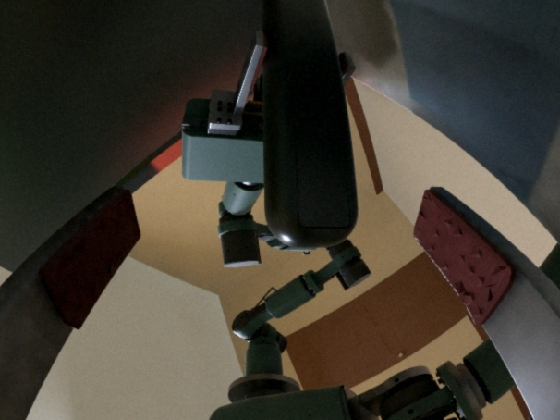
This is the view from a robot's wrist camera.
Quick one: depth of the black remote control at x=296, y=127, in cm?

Approximately 12.6 centimeters.

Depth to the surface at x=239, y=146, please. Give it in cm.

Approximately 21.0 centimeters.

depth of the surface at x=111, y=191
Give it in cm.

Approximately 6.4 centimeters.

